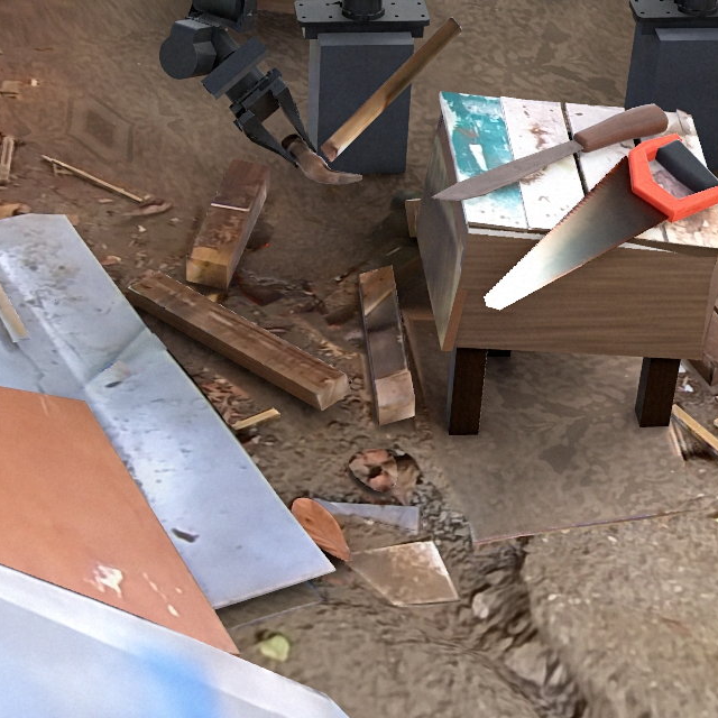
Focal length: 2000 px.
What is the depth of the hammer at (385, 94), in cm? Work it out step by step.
Real size ≈ 25.1 cm
Opposite edges: (325, 155), (457, 23)
Apparent size = √((457 - 325)² + (155 - 23)²) = 187 px
Depth = focal length × real size / apparent size = 2000 × 25.1 / 187 = 268.4 cm
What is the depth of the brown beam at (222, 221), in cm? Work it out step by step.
Real size ≈ 7.2 cm
Opposite edges: (206, 214), (250, 233)
Apparent size = √((250 - 206)² + (233 - 214)²) = 48 px
Depth = focal length × real size / apparent size = 2000 × 7.2 / 48 = 300.0 cm
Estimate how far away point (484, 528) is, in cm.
249.8
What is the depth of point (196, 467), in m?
2.482
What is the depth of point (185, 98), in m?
3.248
